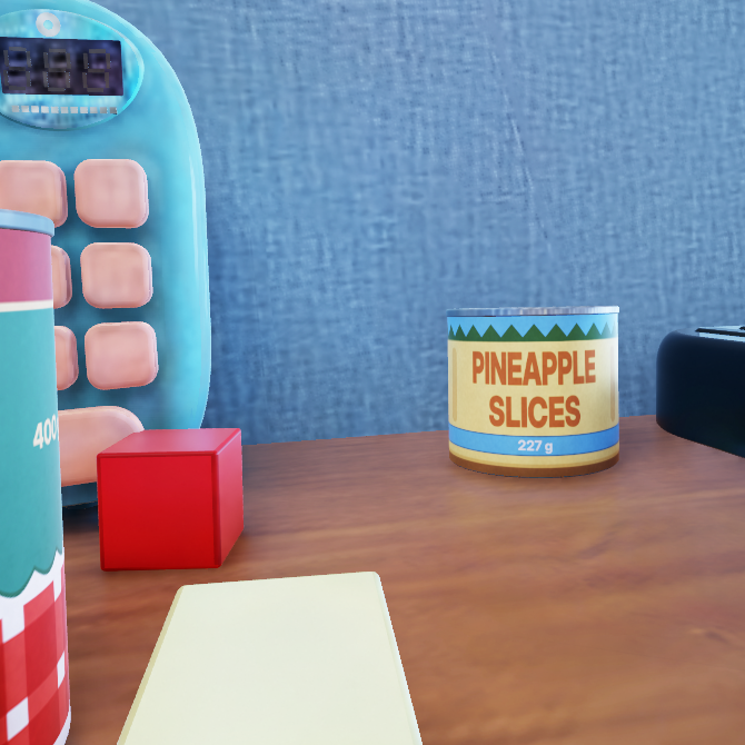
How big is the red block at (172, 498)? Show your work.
Physical size ≈ 3.8 cm
Opposite edges: (97, 501), (242, 497)
Apparent size = √((242 - 97)² + (501 - 497)²) = 145 px
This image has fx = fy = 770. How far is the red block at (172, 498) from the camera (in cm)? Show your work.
Distance from the camera = focal length × physical size / apparent size = 770 × 3.8 / 145 = 20.2 cm
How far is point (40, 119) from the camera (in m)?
0.205
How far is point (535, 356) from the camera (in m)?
0.264
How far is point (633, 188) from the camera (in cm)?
37.7
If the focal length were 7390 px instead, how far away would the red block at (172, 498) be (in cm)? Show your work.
Distance from the camera = focal length × physical size / apparent size = 7390 × 3.8 / 145 = 193.7 cm
